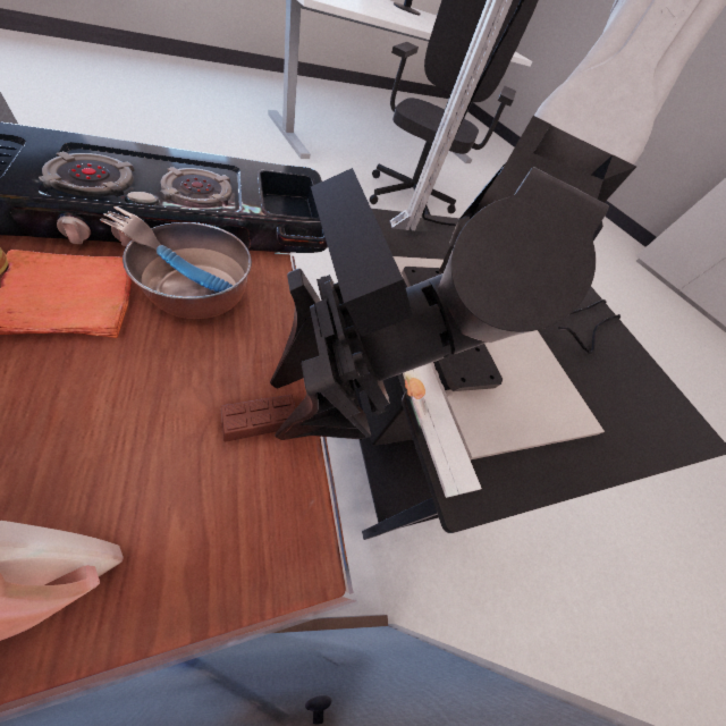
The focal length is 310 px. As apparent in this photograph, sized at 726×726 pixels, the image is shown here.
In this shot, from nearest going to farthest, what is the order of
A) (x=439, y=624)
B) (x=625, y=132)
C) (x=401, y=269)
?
(x=625, y=132), (x=401, y=269), (x=439, y=624)

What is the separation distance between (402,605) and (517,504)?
0.73 m

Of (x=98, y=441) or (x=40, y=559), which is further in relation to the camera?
(x=98, y=441)

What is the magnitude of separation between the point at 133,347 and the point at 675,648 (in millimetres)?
1621

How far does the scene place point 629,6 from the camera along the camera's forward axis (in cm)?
16.8

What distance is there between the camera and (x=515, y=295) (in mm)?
127

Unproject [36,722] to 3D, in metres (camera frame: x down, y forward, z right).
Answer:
(0.350, 0.299, -0.318)

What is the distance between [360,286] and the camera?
0.12 meters

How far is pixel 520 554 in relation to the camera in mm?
987

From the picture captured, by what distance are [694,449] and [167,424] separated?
651 mm

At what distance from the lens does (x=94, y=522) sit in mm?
220

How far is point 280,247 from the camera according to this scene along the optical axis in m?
0.42

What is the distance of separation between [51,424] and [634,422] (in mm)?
651

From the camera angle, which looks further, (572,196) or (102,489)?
(102,489)

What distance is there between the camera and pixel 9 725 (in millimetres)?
293

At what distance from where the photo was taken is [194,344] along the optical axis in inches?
12.50

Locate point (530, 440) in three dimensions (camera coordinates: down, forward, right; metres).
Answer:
(0.089, 0.350, 0.191)

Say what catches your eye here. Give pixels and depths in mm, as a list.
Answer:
- blue handled utensil (142, 230): 318 mm
- orange cloth (94, 295): 310 mm
- chocolate (239, 416): 276 mm
